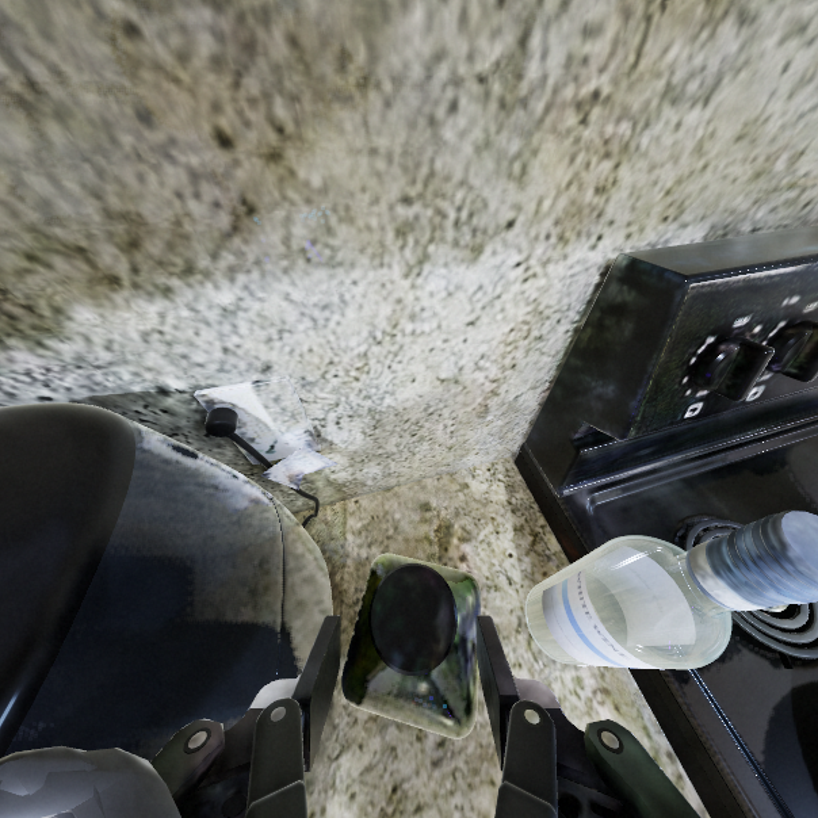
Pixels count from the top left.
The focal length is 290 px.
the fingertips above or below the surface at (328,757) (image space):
above
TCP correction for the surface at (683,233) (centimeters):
right by 23.0, then up by 24.6
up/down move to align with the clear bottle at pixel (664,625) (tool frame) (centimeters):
down by 2.5
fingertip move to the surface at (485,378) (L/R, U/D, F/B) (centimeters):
right by 7.9, then up by 12.9, then forward by 17.8
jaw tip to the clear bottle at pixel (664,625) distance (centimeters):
15.3
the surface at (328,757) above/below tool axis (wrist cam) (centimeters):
down by 22.6
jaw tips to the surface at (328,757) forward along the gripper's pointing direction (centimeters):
15.7
